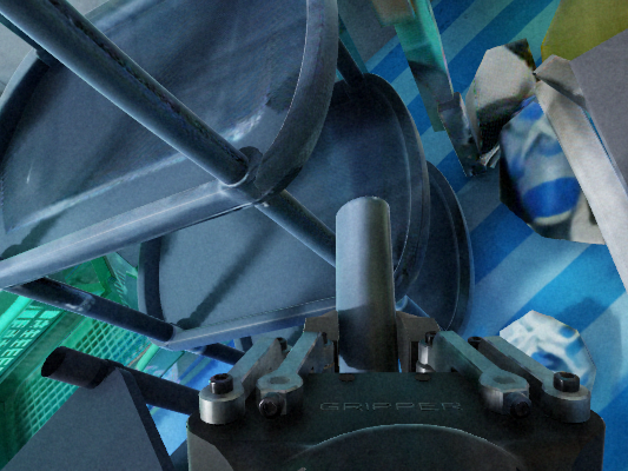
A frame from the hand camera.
Give me the range from the camera to pixel (574,44). Round it. Say it as you would aloud.
Answer:
Seventy-eight centimetres.
Range to pixel (415,67)? Round it. Say it as you would aloud.
Answer:
Seventy centimetres.
whether pixel (448,271) is farther from the viewer than pixel (277,218)
Answer:
Yes.
How far apart, point to point, are pixel (448,271) and pixel (415,67)? Round it. Say it as you would aloud.
Answer:
Thirty centimetres.
